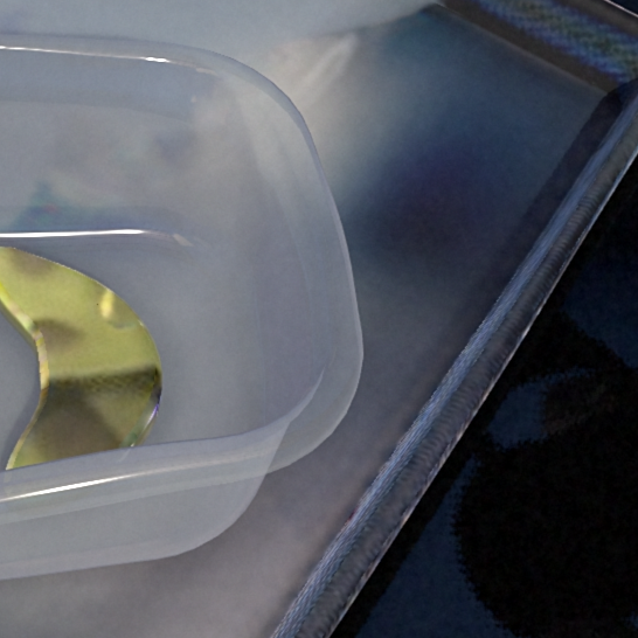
[request] Checking: how far is the green crescent located at (115, 409) from my camera right now? A rough figure will do.
[reply] 26 centimetres
[request] Quick check: how far is the point at (637, 33) from the point at (385, 494)? A rough figure will do.
[reply] 13 centimetres
[request] Seen from the camera, which is farther off, the point at (637, 33) or the point at (76, 341)?
[reply] The point at (637, 33)
[request] What depth would a depth sensor at the camera report for the point at (303, 586)? A rough figure will do.
[reply] 25 centimetres
[request] Give the depth of the point at (385, 494) relative to the camera. A rough figure will do.
[reply] 25 centimetres
